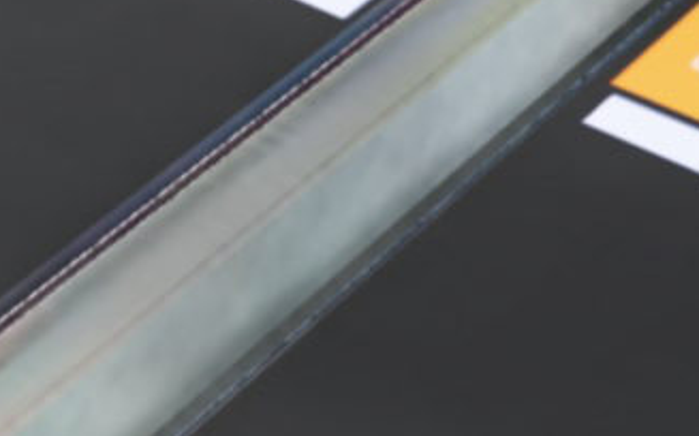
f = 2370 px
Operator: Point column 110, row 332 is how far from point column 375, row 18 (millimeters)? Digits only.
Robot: 70
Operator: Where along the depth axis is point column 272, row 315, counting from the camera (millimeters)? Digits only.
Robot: 265
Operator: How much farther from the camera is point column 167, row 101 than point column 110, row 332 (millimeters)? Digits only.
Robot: 41
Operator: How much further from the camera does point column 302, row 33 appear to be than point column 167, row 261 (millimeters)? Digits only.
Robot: 43
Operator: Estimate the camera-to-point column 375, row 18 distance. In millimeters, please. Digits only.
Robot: 296
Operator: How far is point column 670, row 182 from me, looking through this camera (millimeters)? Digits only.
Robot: 269
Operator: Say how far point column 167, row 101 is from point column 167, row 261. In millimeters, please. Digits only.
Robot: 38
